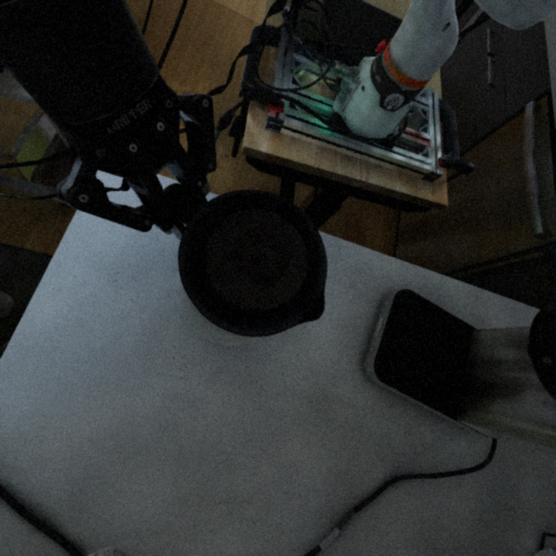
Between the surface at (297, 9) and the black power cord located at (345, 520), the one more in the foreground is the black power cord located at (345, 520).
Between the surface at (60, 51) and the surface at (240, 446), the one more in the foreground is the surface at (60, 51).
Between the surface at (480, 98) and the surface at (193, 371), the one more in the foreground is the surface at (193, 371).
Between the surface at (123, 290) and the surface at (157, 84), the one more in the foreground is the surface at (157, 84).
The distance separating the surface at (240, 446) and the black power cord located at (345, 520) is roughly 189 mm.
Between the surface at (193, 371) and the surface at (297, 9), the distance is 860 mm.
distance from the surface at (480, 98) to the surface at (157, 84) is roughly 1657 mm
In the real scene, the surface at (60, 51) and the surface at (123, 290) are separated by 313 mm, point to point.
